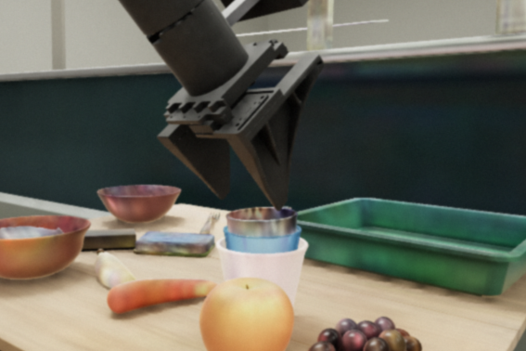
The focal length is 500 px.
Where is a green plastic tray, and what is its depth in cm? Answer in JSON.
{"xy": [481, 253], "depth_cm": 57.0}
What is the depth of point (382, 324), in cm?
42.2
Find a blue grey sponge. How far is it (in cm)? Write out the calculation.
Pixel: (165, 246)
Opposite edges: (135, 242), (215, 246)
Size in pixels = sqrt((215 - 135)^2 + (246 - 242)^2) = 80 px
Actual size ≈ 12.0 cm
Depth = focal length * actual size / size in pixels = 500 * 12.0 / 80 = 75.0 cm
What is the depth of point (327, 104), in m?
1.101
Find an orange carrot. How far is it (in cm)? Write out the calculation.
Pixel: (127, 296)
Opposite edges: (106, 301), (208, 280)
Size in pixels = sqrt((208 - 106)^2 + (301 - 280)^2) = 104 px
Actual size ≈ 11.4 cm
Depth = focal length * actual size / size in pixels = 500 * 11.4 / 104 = 54.8 cm
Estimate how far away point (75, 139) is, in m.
1.613
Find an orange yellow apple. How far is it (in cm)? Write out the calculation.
Pixel: (236, 314)
Opposite edges: (199, 325), (293, 325)
Size in pixels = 293 - 199 = 94 px
Actual size ≈ 7.5 cm
Depth = focal length * actual size / size in pixels = 500 * 7.5 / 94 = 39.9 cm
